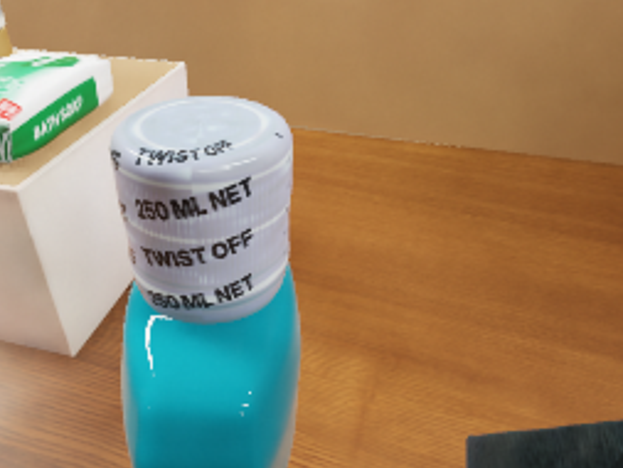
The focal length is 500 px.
1. Camera distance of point (x=20, y=30), in cm?
approximately 51.0 centimeters
2. Compute the norm of the vector from point (x=267, y=316) to the teal mouthwash bottle at pixel (x=200, y=461). Give it in cm.
approximately 2.8 centimeters
3. Point (x=87, y=402): how much farther than the teal mouthwash bottle at pixel (x=200, y=461), in cm?
approximately 14.9 centimeters
4. Give me the depth of point (x=454, y=407). Give it in cm.
approximately 25.1 centimeters
5. From this vantage point, how far off is point (x=309, y=400), in cm?
approximately 24.6 centimeters
6. Not the pixel distance, the real one: how far is point (x=87, y=402) from point (x=309, y=400), in cm?
approximately 10.8 centimeters
7. Estimate depth: point (x=390, y=410). Give it in cm.
approximately 24.6 centimeters
8. What is the depth value of point (x=373, y=166), in cm?
approximately 45.3 centimeters
